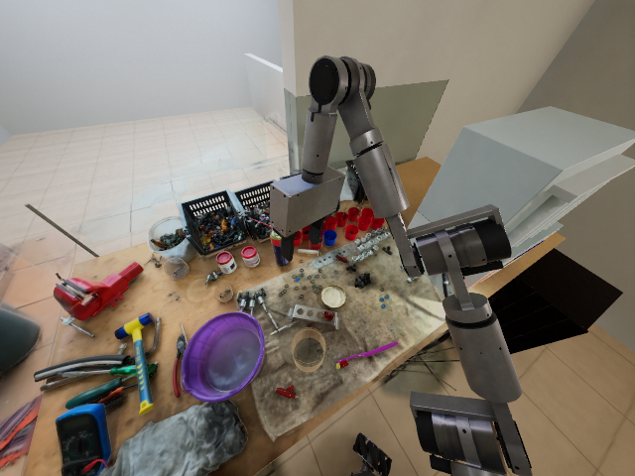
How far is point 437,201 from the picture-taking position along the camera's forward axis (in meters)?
0.611

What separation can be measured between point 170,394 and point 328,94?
2.401 ft

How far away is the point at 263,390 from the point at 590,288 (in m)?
1.561

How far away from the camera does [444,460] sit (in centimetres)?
34.3

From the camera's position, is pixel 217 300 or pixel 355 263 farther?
pixel 355 263

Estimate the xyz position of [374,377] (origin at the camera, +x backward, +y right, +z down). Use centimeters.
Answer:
(-54.5, 15.3, 37.4)

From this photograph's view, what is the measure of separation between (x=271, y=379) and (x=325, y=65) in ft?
2.163

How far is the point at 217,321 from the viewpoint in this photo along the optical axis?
1.667 ft

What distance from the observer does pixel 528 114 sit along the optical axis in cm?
55.4

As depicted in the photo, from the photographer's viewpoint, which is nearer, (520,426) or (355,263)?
(355,263)

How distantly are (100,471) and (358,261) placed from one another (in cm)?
79.7

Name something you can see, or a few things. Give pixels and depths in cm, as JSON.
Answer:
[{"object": "purple bucket", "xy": [227, 336], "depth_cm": 54.0}, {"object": "dirty work mat", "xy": [366, 328], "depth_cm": 62.5}, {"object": "black parts basket", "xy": [190, 215], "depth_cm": 82.5}]

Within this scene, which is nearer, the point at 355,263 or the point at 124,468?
the point at 124,468

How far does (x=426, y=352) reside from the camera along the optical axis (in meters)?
1.427

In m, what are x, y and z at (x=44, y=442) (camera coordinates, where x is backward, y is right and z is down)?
(-0.446, -0.601, 0.450)

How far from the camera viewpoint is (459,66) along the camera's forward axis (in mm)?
1060

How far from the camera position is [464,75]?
1116 millimetres

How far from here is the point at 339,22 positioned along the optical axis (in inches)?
27.58
